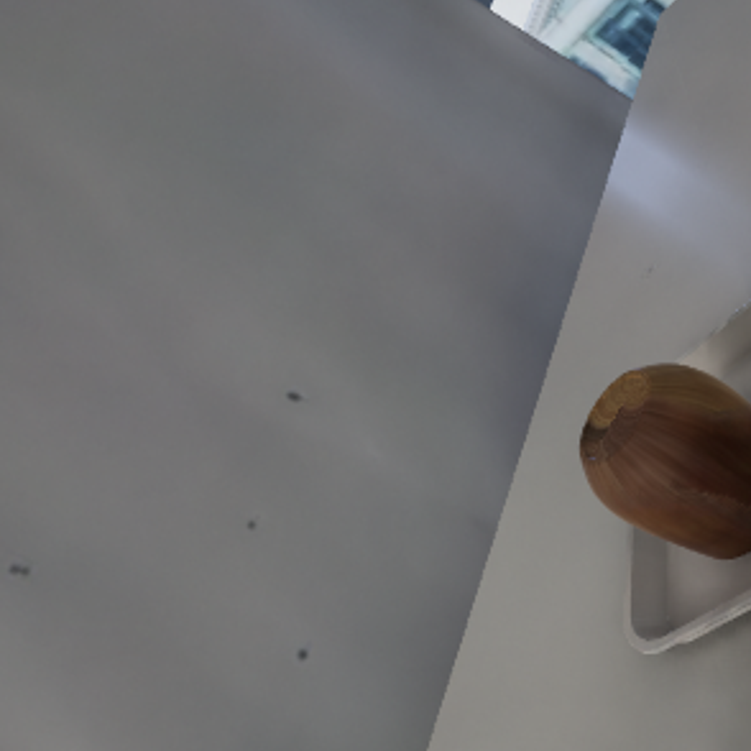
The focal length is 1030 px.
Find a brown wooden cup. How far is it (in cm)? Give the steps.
Location: (711, 468)
Edges: (643, 530), (736, 391)
Size in the image = √((736 − 643)² + (530 − 391)²) = 167 px
Real size ≈ 7.3 cm
Distance = focal length × real size / size in the image = 1030 × 7.3 / 167 = 45.0 cm
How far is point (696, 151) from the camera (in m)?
0.725
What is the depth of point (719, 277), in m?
0.609
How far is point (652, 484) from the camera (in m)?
0.432
